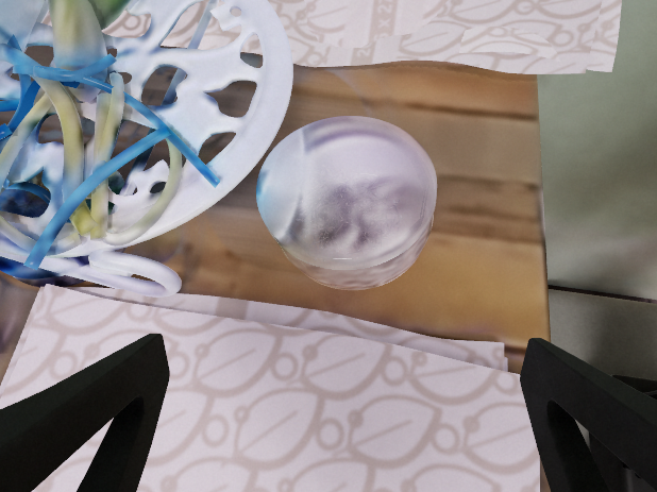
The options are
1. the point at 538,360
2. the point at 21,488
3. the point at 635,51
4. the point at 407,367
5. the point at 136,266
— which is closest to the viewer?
the point at 21,488

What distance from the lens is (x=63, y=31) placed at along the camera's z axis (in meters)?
0.264

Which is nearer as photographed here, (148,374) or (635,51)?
(148,374)

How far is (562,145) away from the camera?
53.0 cm

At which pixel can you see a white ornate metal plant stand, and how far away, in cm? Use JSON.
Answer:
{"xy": [182, 117], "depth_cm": 24.8}

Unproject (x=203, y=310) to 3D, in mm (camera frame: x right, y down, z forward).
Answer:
(-71, 36, 267)

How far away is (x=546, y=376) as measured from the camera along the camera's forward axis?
0.101 meters

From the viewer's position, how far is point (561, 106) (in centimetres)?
47.5

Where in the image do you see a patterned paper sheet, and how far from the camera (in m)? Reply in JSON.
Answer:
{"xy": [417, 341], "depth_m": 0.258}

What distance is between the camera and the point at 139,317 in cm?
26.3

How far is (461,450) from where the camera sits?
23.2 cm

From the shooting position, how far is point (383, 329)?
26.0 centimetres

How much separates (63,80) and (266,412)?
0.653 ft

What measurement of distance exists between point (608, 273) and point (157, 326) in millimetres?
838

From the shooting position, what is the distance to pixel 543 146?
53.8 cm

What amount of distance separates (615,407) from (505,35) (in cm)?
30.3

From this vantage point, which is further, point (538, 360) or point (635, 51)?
point (635, 51)

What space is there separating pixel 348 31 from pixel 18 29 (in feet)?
0.671

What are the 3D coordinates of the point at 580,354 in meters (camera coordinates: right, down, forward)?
(0.410, 0.174, 0.735)
